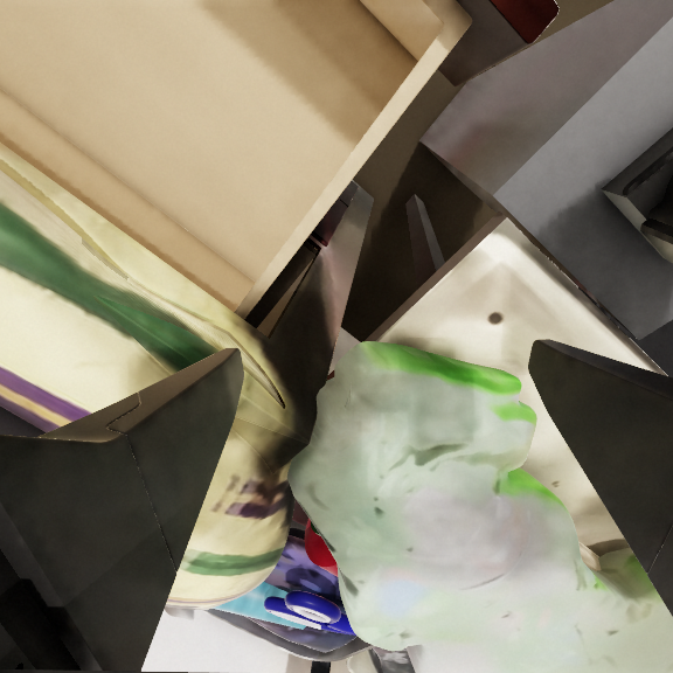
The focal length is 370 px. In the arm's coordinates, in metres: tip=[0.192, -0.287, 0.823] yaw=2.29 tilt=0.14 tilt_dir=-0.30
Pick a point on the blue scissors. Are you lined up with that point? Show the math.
Blue scissors: pixel (305, 604)
Where the gripper would land: (392, 152)
Offset right in the image ≈ -0.061 m
Offset up in the image ≈ -0.292 m
Image right, in the arm's axes = (cos(yaw), sin(yaw)) = (cos(2.29), sin(2.29)) = (-0.659, 0.752)
Image up, in the arm's axes = (-sin(yaw), cos(yaw)) = (-0.752, -0.659)
Move = offset right × image right + offset up × image up = -0.061 × (-0.659, 0.752) + (-0.292) × (-0.752, -0.659) = (0.260, 0.147) m
New position = tip + move = (0.192, -0.287) + (0.260, 0.147) = (0.452, -0.140) m
Length of the move = √(0.260² + 0.147²) = 0.299 m
Lined up (within 0.02 m)? 0.299 ≥ 0.02, so no
